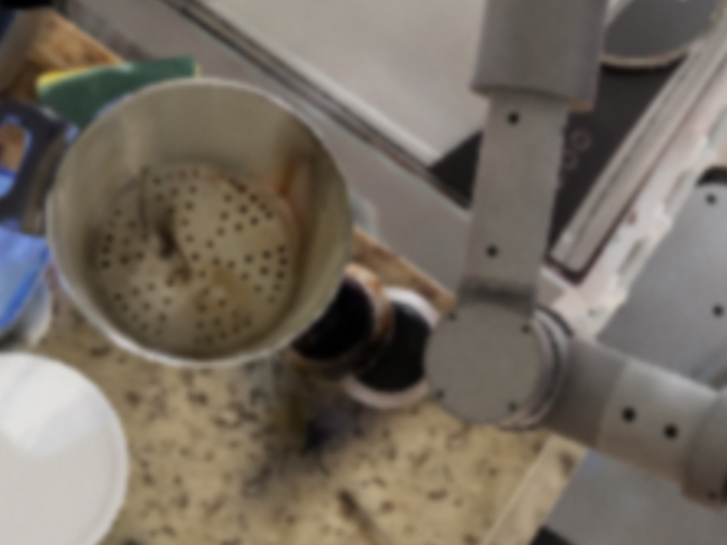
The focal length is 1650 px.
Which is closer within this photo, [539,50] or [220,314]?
[539,50]

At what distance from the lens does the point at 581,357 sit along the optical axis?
798 millimetres

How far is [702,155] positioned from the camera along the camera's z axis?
1.406m

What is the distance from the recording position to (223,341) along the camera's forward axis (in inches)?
42.22

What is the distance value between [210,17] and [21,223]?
362 mm

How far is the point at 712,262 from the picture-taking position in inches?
76.78

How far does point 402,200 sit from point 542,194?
0.601 metres

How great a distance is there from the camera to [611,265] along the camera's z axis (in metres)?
1.315

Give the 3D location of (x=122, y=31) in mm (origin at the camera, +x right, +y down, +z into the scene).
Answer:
(-202, -203, 1421)

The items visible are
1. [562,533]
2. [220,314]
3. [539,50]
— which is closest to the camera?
[539,50]

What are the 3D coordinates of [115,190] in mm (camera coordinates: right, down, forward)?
(-159, -53, 1089)

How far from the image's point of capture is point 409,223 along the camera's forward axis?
1395 mm

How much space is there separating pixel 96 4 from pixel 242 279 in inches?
16.50

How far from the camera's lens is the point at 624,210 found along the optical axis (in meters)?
1.316

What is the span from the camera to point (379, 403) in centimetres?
115.1

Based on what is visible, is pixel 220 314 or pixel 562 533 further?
pixel 562 533

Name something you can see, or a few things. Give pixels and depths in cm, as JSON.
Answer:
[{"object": "white tub", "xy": [17, 458], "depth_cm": 93.1}, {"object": "perforated steamer insert", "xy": [187, 279], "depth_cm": 108.0}, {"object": "aluminium steamer pot", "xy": [246, 122], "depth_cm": 106.2}]

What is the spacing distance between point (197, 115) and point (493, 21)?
338 millimetres
